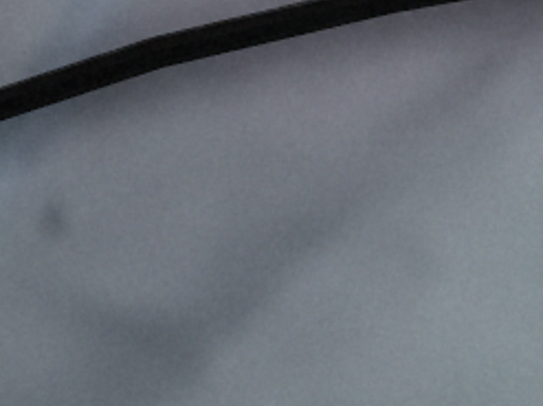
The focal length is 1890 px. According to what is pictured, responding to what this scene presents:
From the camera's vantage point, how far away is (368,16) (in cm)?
20.8

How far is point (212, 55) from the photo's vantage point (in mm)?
207

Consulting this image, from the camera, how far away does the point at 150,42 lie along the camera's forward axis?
0.20 metres

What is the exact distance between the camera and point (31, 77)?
0.670 feet
